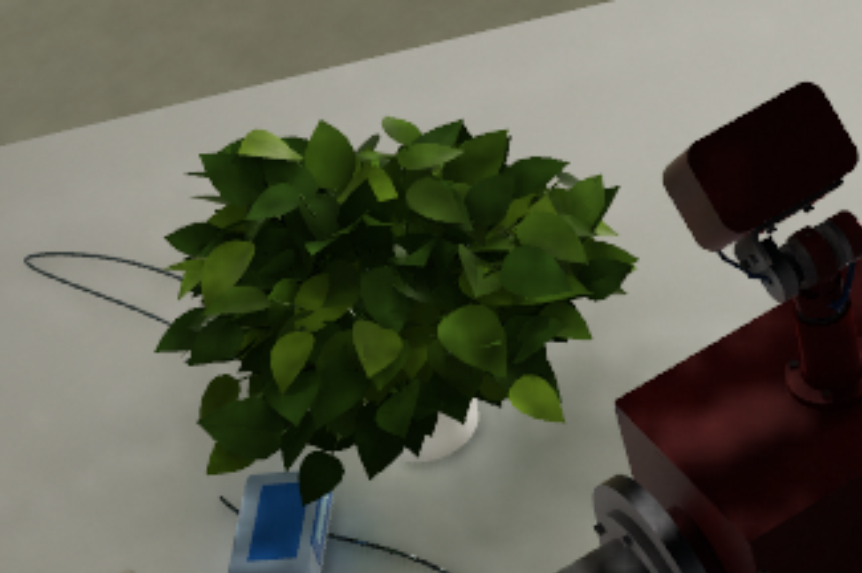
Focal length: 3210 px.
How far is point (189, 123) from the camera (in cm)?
365.1
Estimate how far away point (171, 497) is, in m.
3.230
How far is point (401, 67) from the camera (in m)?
3.650
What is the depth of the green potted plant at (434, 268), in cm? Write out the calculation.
Physical span ≈ 43.6 cm
Endpoints: (170, 352), (604, 215)
Span in pixels = √((604 - 170)² + (352 - 215)²) = 455 px
Depth = focal length × physical span / span in pixels = 3210 × 43.6 / 455 = 307.6 cm
